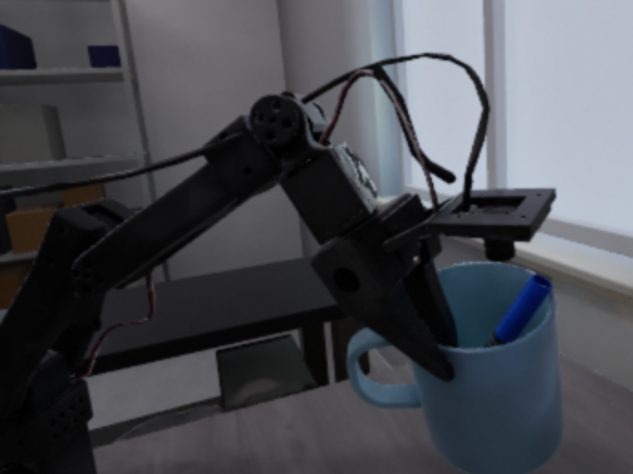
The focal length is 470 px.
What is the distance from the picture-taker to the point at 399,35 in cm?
151.3

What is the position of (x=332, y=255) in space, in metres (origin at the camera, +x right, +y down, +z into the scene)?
(0.011, 0.008, 0.231)

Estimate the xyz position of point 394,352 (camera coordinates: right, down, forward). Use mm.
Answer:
(316, 429, 1770)

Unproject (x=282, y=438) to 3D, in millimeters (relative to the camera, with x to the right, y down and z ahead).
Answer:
(-24, 178, 435)

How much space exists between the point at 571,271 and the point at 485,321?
522mm

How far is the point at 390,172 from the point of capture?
5.385 feet

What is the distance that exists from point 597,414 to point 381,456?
0.198 m

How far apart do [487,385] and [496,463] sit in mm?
64

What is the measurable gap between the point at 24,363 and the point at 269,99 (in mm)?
215

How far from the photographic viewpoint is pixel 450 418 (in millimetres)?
276

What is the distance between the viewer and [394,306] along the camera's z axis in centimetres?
23.2

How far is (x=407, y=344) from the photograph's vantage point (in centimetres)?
24.3

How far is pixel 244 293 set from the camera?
1.119m

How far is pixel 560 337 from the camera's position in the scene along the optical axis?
86.0 centimetres

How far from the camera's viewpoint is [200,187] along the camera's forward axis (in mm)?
249

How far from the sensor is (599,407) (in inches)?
16.09
